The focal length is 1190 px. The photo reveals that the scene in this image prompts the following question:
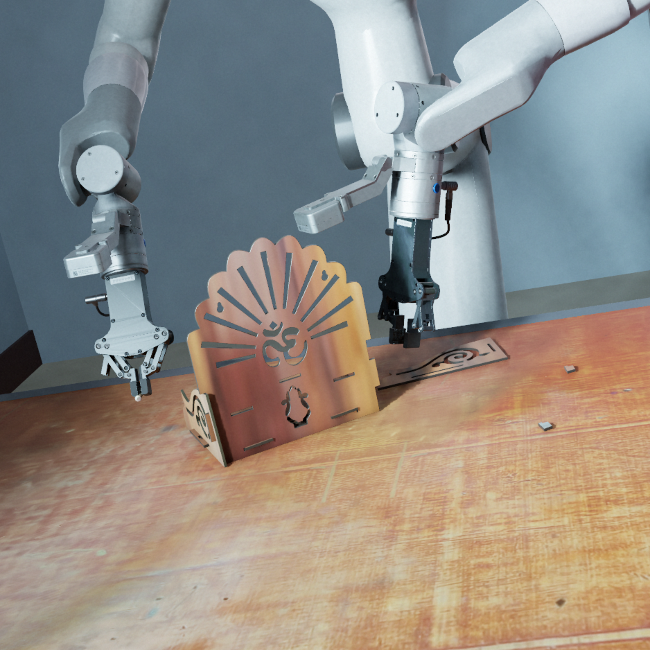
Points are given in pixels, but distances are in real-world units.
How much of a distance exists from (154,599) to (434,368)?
0.51 m

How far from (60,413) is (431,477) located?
61.2 cm

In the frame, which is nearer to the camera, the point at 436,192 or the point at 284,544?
the point at 284,544

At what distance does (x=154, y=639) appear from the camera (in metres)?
0.95

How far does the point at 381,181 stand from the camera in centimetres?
131.8

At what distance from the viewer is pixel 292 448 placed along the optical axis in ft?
4.18

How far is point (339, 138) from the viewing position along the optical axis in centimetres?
154.5

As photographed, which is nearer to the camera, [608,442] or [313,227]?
[608,442]

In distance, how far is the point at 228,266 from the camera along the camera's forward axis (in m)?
1.21

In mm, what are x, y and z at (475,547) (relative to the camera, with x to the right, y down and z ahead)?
(124, 183, 986)

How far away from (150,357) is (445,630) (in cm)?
62.6

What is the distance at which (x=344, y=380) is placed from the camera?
1296 mm

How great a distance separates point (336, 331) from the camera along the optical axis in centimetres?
127.9

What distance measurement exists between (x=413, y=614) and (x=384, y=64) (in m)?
0.80

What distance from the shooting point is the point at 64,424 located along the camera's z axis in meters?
1.50

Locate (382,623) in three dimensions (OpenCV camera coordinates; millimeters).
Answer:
(43, 226, 905)

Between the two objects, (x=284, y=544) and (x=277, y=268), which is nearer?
(x=284, y=544)

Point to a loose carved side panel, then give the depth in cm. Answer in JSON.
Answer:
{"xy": [466, 364], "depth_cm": 139.6}

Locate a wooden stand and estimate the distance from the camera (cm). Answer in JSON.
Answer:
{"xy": [228, 422], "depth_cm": 125.7}
